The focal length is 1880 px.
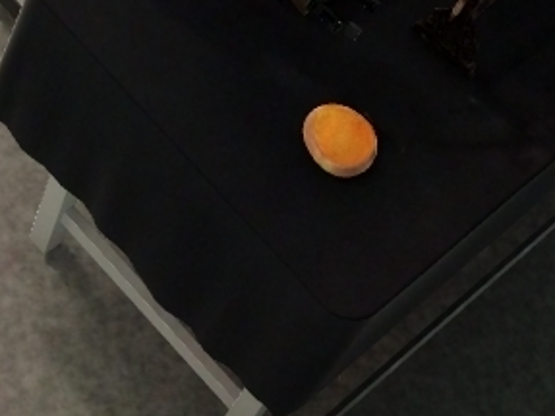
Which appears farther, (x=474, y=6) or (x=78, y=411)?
(x=78, y=411)

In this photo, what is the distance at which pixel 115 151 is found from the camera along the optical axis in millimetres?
2564

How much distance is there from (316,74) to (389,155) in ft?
0.490

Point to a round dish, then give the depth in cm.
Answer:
(331, 128), 248.8 cm

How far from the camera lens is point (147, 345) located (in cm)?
310.2

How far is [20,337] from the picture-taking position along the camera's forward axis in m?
3.052

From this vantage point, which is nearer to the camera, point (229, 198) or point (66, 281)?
point (229, 198)

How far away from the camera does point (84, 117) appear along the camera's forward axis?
2.569m

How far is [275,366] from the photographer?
257.3 centimetres

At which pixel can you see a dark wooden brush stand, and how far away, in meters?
[457,28], 2.522 meters

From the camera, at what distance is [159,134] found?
2442 mm

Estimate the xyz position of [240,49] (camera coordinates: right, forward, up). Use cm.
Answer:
(-4.9, 251.3, 21.2)

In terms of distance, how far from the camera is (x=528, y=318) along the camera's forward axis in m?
3.307

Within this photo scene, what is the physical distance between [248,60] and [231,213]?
0.222m

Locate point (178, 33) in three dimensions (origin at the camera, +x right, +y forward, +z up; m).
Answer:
(-0.131, 2.498, 0.232)

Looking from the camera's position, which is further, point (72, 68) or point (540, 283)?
point (540, 283)

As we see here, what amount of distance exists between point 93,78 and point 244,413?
2.186ft

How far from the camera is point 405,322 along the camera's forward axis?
3.241 m

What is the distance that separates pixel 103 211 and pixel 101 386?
18.38 inches
